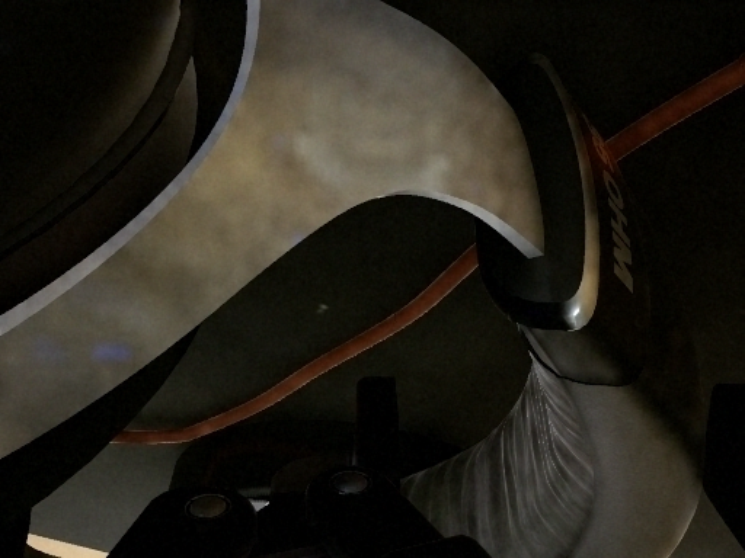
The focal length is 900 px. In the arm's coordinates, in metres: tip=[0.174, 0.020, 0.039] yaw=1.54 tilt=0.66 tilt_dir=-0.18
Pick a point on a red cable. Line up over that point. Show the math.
Red cable: at (422, 301)
Going straight down, the gripper lands at: (548, 371)
Gap right in the picture ≈ -0.026 m
Gap up in the picture ≈ 0.000 m
Picture right, in the arm's axes = (cos(yaw), sin(yaw)) = (cos(1.54), sin(1.54)) = (0.031, 1.000)
Picture up, in the arm's axes = (-sin(yaw), cos(yaw)) = (-1.000, 0.031)
Move = gap right * picture right + gap up * picture up = -0.026 * (0.031, 1.000) + 0.000 * (-1.000, 0.031) = (-0.001, -0.026) m
New position = tip + move = (0.174, 0.020) + (-0.001, -0.026) = (0.173, -0.006) m
Length of the move = sqrt((-0.001)^2 + (-0.026)^2) = 0.026 m
Lined up before the move (within 0.02 m)? 0.026 >= 0.02, so no
